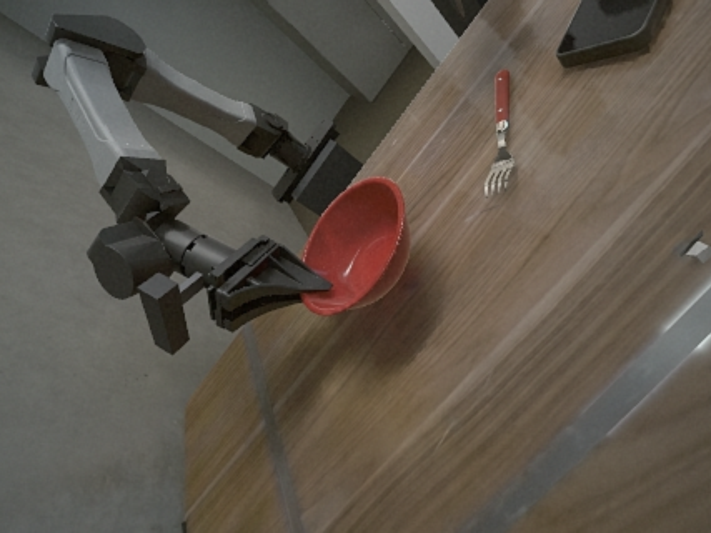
Comparing point <643, 463> with the fork @ <503, 119>, the object at greater depth is the fork @ <503, 119>.
The image puts the red bowl @ <357, 259> at a depth of 472 mm.
The camera depth at point <675, 508> is 218 mm.
In this image, the depth of point <140, 388> is roughly 694 mm.
In camera coordinates, point <315, 448> has a depth of 430 mm.
The z-distance from the camera to point <505, 532> is 268 mm.
Going straight from the red bowl @ <357, 259> to the fork @ <503, 119> covers 227 mm.
